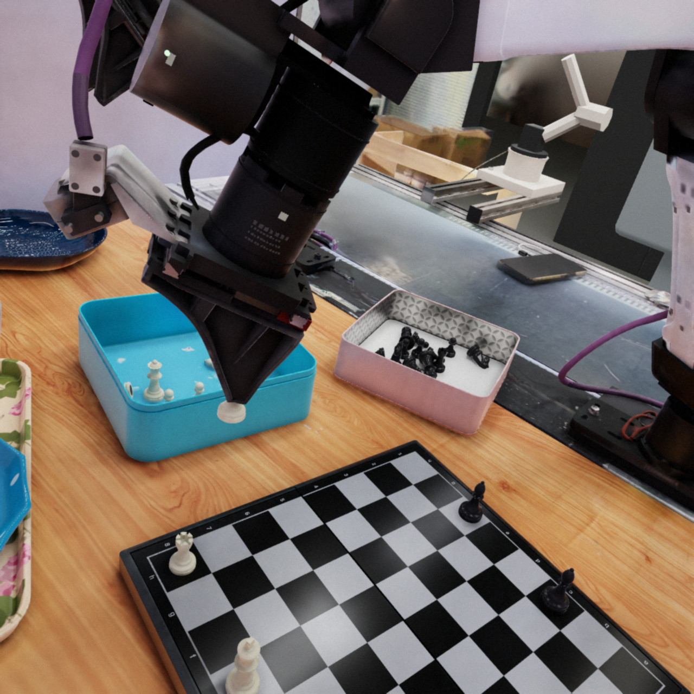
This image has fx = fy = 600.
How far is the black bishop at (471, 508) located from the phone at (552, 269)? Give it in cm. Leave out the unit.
67.4

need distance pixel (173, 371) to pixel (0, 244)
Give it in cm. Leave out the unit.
34.9

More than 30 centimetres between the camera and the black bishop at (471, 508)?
yes

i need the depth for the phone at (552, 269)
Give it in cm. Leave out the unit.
105.6

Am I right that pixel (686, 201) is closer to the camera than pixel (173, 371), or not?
yes

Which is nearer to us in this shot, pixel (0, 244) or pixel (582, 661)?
pixel (582, 661)

